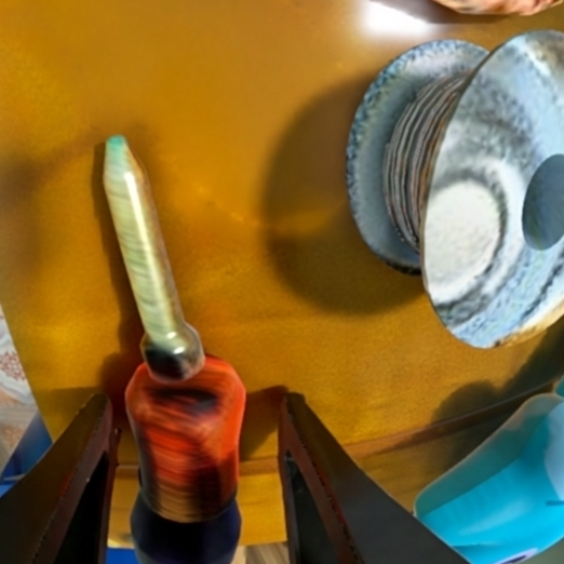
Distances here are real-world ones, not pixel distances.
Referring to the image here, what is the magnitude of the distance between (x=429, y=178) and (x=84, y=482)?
81 millimetres

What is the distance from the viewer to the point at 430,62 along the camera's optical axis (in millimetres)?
70

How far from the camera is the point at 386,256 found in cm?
8.8

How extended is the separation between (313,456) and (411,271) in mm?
47

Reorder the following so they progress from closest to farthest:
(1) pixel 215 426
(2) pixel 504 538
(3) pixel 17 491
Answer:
(3) pixel 17 491, (1) pixel 215 426, (2) pixel 504 538

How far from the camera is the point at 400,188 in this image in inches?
2.80

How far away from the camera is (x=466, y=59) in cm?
7.1

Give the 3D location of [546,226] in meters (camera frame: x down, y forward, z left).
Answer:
(-0.008, 0.064, -0.051)

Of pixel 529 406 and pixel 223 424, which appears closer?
pixel 223 424

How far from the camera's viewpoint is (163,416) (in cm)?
6.9

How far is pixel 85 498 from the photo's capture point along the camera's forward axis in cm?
7.7

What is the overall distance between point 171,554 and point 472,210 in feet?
0.338

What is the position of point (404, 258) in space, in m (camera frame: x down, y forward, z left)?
(-0.005, 0.089, -0.029)

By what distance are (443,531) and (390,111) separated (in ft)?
0.356

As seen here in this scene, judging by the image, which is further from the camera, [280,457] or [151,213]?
[280,457]

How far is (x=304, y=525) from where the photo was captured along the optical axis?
0.275ft

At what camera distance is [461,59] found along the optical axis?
7.1 centimetres
